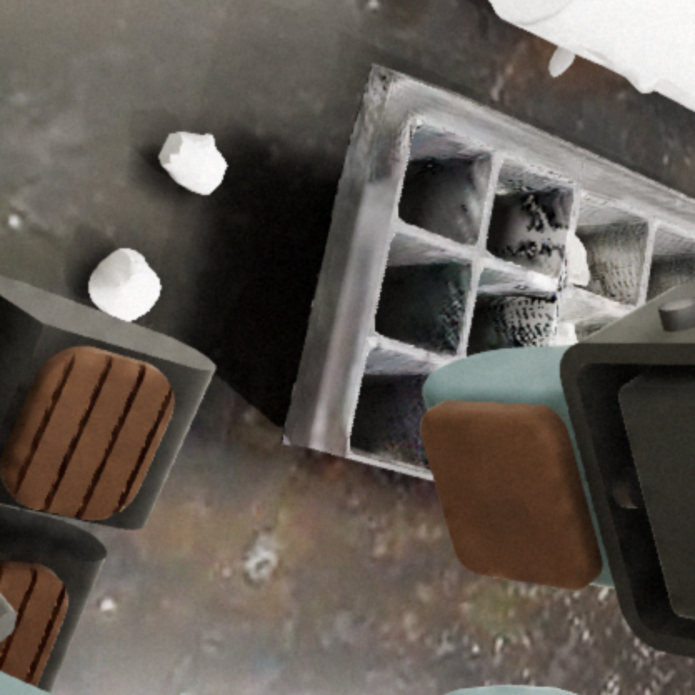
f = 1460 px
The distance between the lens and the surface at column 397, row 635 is 371 mm.
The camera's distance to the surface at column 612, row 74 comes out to 422 mm.
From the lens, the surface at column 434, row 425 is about 150 mm away.
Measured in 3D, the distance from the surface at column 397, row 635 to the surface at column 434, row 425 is 231 mm.
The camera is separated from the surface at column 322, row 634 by 359 mm.
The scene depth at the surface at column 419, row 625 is 375 mm.
